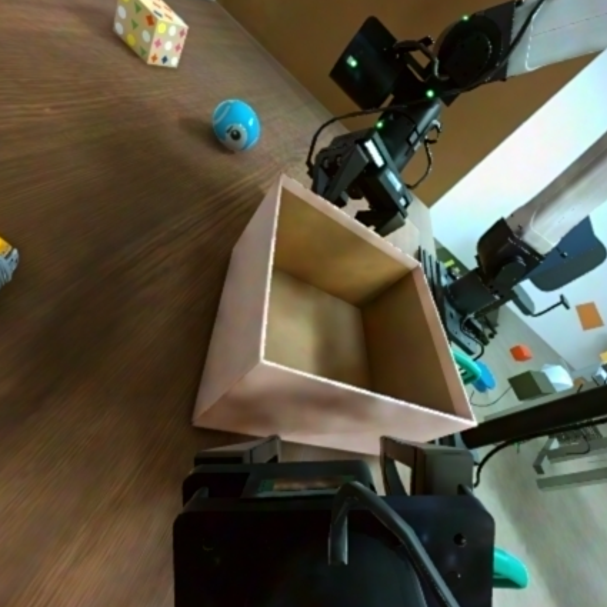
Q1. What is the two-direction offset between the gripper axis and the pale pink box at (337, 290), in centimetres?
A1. right by 1.1 cm, up by 10.3 cm

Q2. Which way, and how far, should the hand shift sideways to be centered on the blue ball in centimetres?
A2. left by 12.1 cm

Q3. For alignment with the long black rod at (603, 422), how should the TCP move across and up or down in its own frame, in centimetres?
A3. right by 23.7 cm, down by 1.1 cm

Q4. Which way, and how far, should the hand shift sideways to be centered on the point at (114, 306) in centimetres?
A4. left by 15.2 cm

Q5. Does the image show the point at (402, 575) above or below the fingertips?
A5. below

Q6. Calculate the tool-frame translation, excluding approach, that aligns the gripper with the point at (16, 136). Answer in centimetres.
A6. left by 24.5 cm, up by 22.2 cm

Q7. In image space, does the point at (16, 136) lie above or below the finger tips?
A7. above

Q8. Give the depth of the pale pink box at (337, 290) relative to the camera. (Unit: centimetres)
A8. 36.6 cm

